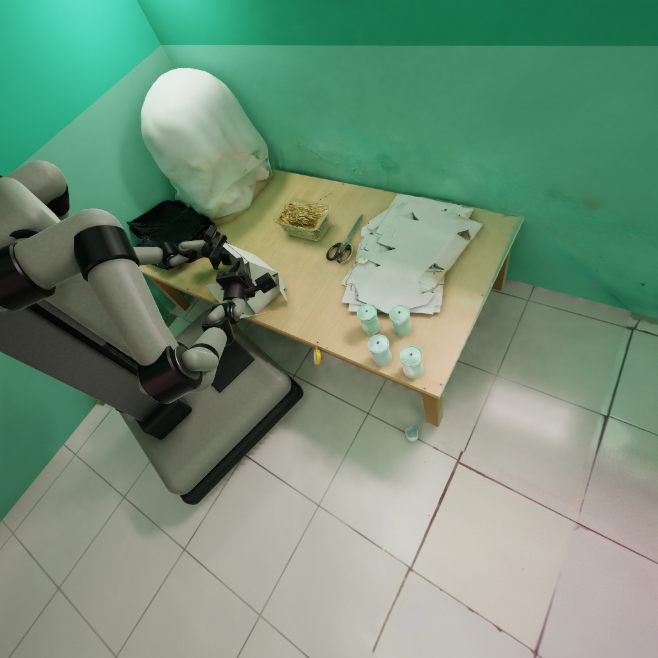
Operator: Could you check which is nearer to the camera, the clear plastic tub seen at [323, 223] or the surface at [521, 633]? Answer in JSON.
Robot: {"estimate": "surface at [521, 633]"}
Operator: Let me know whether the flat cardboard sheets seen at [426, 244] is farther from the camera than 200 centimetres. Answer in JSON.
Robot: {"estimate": false}
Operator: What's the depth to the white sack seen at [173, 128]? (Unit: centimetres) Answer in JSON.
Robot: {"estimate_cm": 118.5}
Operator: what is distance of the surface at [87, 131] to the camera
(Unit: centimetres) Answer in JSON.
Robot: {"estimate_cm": 124.2}
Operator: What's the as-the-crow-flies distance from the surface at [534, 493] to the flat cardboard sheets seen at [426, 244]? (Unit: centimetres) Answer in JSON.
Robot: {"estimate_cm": 74.2}
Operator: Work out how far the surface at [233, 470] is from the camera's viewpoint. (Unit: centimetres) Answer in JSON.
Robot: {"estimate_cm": 129.8}
